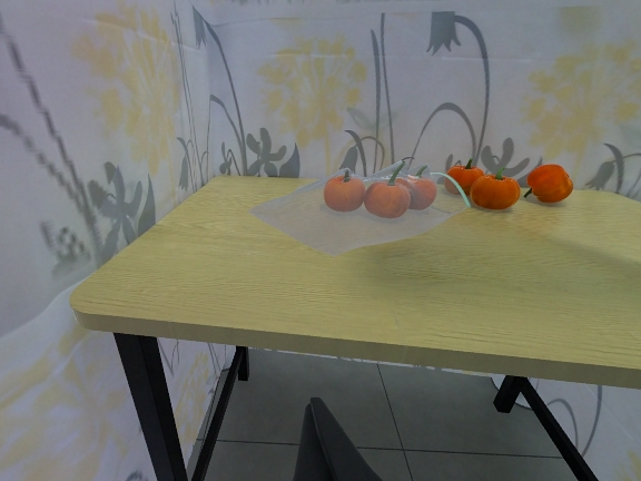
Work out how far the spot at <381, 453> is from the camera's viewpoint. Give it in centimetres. 93.9 cm
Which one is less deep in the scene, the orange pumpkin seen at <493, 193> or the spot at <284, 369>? the orange pumpkin seen at <493, 193>
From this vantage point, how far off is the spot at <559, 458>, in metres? 1.004 m
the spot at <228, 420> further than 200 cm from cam no
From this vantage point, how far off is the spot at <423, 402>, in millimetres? 1115 mm
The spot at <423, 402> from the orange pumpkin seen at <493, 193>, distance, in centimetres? 79.3 cm
